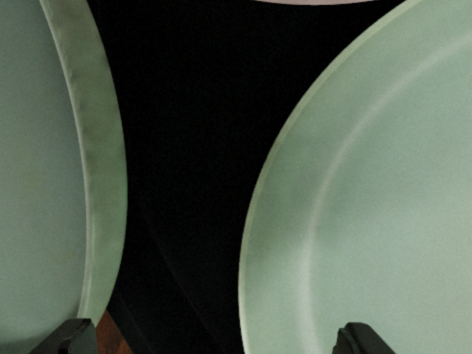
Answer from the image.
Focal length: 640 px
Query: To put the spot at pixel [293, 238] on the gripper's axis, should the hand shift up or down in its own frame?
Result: down
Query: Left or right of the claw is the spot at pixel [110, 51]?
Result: left
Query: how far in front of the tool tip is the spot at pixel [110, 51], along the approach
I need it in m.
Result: 0.129 m
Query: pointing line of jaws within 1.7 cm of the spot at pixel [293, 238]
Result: no
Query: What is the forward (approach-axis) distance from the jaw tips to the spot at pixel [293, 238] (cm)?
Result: 8.1 cm
